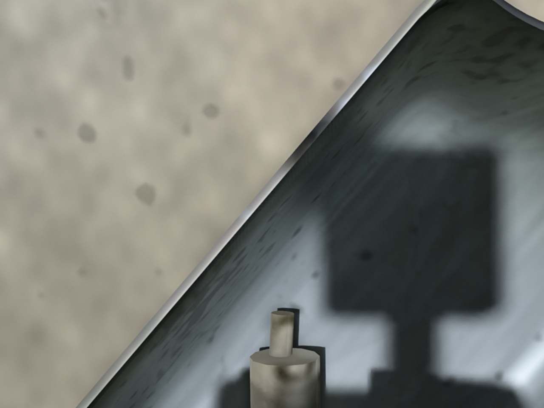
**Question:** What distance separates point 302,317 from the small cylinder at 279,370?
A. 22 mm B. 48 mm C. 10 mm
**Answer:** A

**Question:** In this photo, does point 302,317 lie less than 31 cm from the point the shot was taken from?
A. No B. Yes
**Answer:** B

